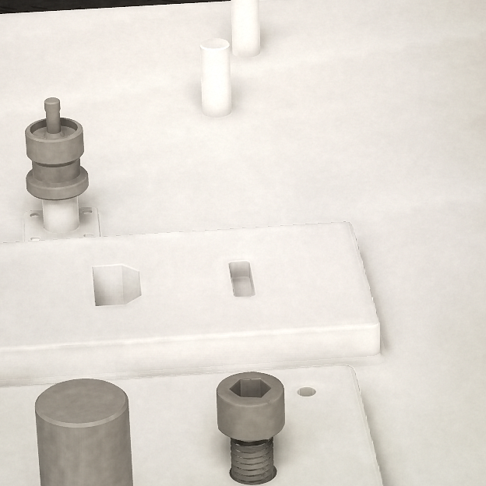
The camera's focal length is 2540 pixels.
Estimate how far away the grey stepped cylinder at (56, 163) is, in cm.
59.2
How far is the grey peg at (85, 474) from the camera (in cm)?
43.7
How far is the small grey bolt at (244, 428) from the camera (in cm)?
47.6
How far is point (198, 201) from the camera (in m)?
0.61
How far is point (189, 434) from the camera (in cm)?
49.8
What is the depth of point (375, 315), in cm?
54.0
